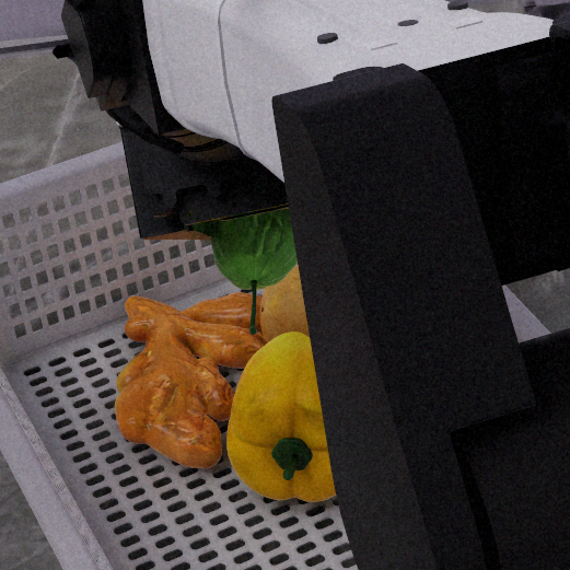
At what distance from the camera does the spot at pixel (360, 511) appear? 0.354 metres
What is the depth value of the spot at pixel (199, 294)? 0.969 metres
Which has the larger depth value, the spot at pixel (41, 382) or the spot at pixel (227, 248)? the spot at pixel (41, 382)
